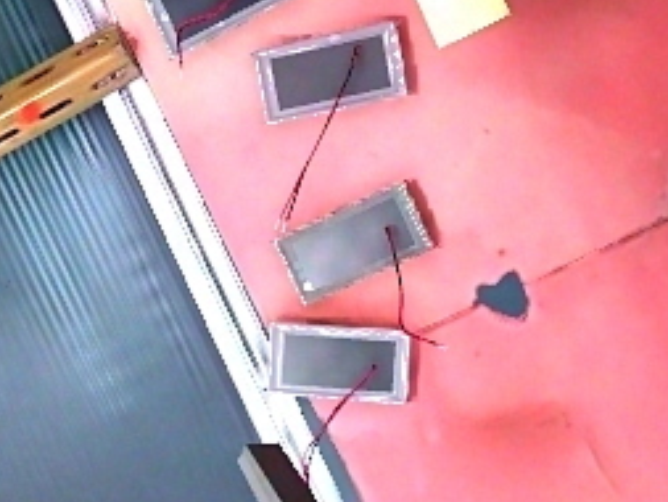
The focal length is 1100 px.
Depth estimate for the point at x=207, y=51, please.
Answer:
Approx. 34.5 inches
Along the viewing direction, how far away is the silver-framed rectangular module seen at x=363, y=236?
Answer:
Approx. 34.2 inches
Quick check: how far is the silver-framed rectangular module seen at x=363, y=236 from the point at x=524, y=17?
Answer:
Approx. 8.1 inches
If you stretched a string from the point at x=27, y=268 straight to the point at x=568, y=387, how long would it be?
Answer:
Approx. 17.6 inches
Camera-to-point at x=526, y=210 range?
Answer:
Approx. 34.6 inches
